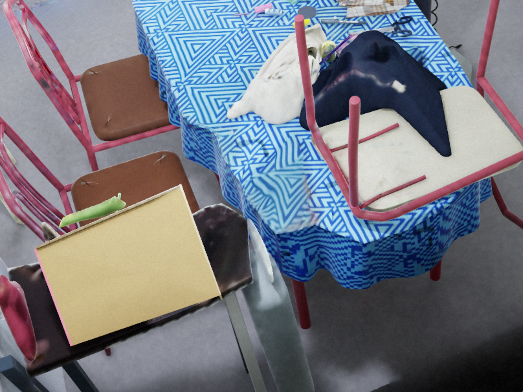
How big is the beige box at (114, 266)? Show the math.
Real size ≈ 37.1 cm
Opposite edges: (49, 290), (199, 235)
Size in pixels = √((199 - 49)² + (290 - 235)²) = 160 px
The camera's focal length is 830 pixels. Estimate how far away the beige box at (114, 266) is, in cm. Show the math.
Distance from the camera = focal length · real size / size in pixels = 830 · 37.1 / 160 = 192.5 cm
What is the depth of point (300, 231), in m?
2.208
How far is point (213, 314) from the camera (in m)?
2.960
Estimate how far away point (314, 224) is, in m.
2.204
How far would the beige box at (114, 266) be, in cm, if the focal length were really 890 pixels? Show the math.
Distance from the camera = focal length · real size / size in pixels = 890 · 37.1 / 160 = 206.4 cm
